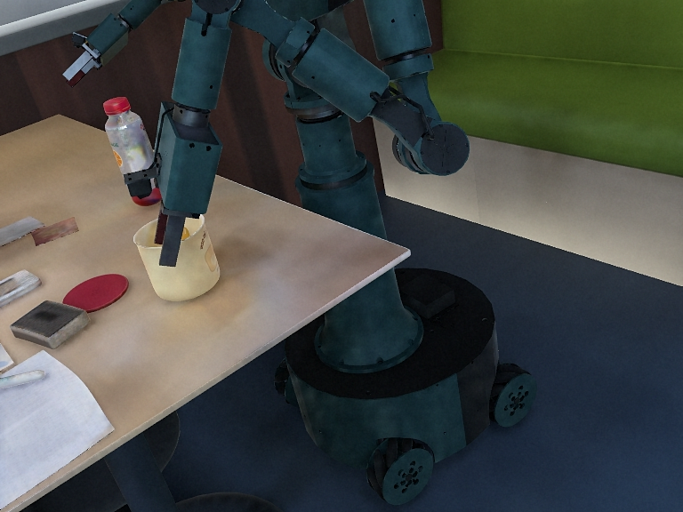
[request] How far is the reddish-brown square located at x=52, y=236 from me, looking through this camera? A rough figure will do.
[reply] 4 feet.
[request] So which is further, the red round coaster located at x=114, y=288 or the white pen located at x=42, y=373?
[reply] The red round coaster.
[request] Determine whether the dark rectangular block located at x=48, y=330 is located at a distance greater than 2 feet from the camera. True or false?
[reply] True.
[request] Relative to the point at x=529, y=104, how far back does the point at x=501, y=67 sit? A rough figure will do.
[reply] 1 foot.
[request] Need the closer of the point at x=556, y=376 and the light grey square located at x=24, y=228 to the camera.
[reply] The light grey square located at x=24, y=228.
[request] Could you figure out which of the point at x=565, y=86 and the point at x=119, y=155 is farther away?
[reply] The point at x=565, y=86.
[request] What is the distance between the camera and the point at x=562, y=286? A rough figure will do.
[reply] 7 feet.
